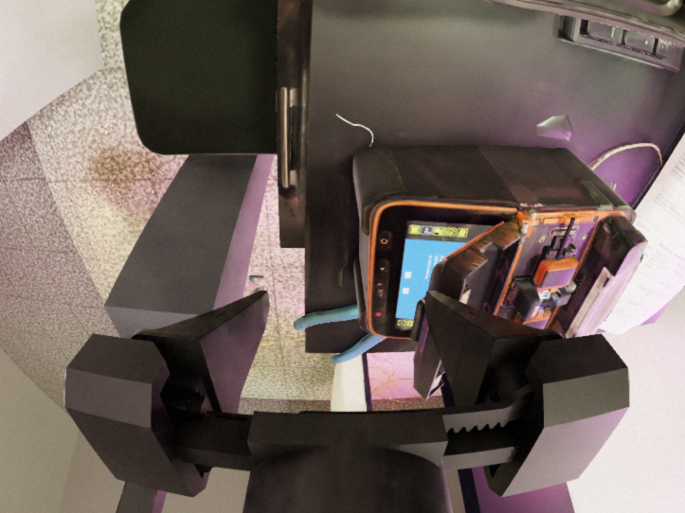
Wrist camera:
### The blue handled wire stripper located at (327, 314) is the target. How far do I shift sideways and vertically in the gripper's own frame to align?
left: 20 mm, then down: 127 mm

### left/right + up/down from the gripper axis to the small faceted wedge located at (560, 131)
right: 178 mm, then up: 72 mm

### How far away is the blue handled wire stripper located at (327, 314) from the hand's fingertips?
about 204 mm

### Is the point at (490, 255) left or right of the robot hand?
right

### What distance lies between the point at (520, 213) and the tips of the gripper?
about 118 mm

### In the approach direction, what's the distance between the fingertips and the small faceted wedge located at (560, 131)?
about 126 mm

